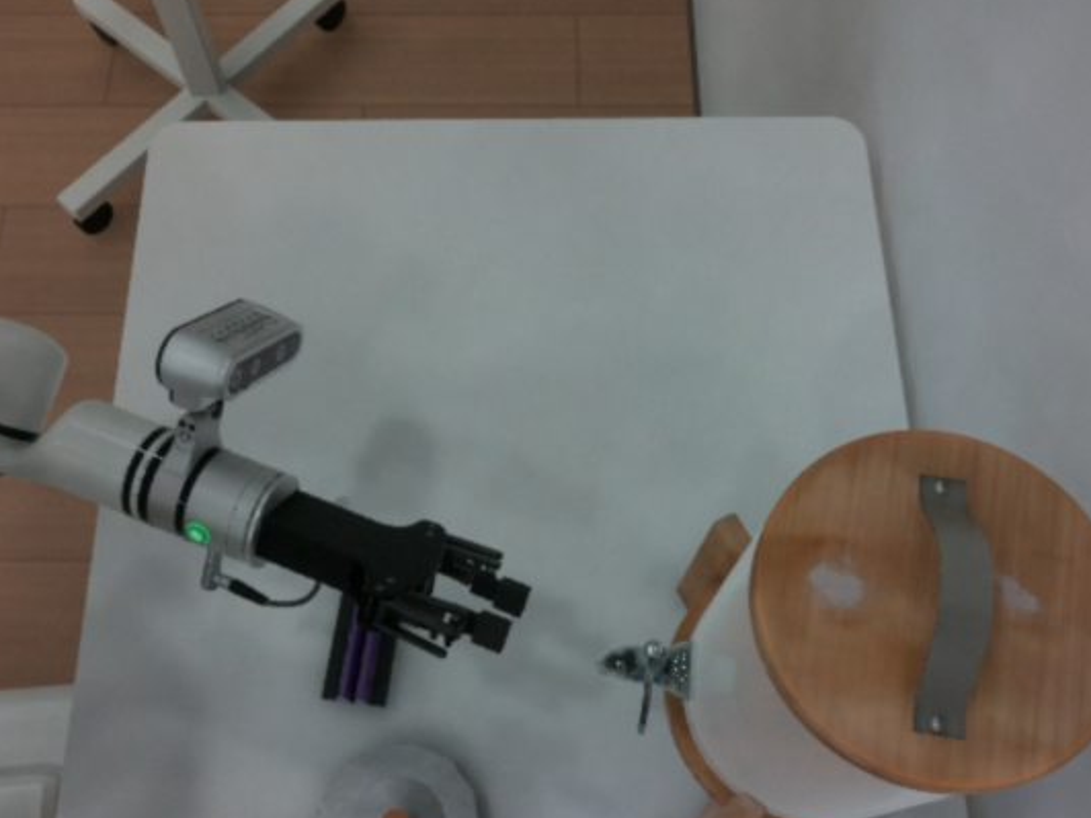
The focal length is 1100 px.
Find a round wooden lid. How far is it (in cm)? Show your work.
Pixel: (964, 579)
Edges: (799, 474), (1078, 753)
Size in the image = √((1078 − 799)² + (753 − 474)²) = 395 px
Physical size ≈ 15.0 cm
Distance = focal length × physical size / size in the image = 1100 × 15.0 / 395 = 41.8 cm
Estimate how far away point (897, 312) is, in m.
0.880
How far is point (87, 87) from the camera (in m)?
1.865
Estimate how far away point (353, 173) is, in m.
0.906
